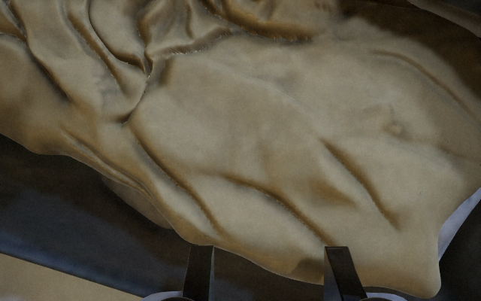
The alignment correction needed for the spot at (161, 99) in the end effector's frame is 3.5cm left and 5.2cm up.
The gripper's remaining advance to be level with the spot at (239, 19) is 4.7cm.
Judging by the wrist camera, the tool tip reaches alignment with the spot at (449, 278) by moving down.
